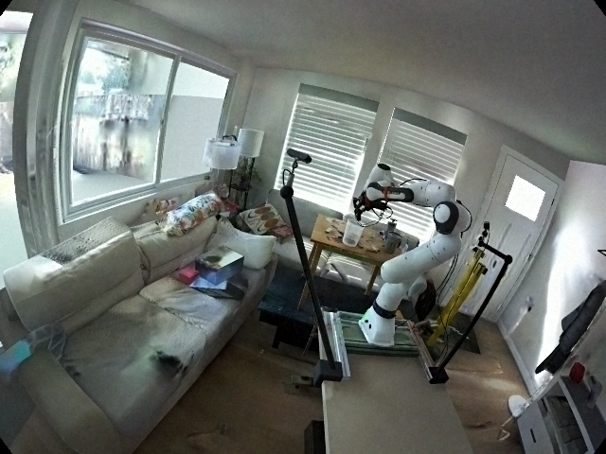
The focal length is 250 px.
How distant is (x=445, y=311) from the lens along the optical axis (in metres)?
2.311

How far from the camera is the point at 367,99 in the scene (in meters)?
2.449

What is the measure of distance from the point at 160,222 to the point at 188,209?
0.288 meters

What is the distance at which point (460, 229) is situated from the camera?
2.729 ft

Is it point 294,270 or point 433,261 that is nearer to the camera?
point 433,261

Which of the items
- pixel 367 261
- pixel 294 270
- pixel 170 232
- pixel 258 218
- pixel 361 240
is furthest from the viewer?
pixel 258 218

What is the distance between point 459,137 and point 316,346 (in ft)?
8.212

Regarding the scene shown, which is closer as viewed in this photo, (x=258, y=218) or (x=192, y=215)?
(x=192, y=215)

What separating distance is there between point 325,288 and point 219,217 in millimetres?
1236

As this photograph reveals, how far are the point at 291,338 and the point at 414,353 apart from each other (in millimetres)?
970

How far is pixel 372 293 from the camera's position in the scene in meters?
2.034

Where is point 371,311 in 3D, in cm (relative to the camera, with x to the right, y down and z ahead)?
(32.4, 40.0, 112.4)

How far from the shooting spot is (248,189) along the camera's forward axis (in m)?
3.026

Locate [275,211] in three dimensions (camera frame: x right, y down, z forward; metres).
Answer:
(-0.300, -0.168, 2.713)

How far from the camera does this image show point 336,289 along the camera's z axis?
1967 mm

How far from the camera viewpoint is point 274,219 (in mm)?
2608

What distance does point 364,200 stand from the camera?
1.247 meters
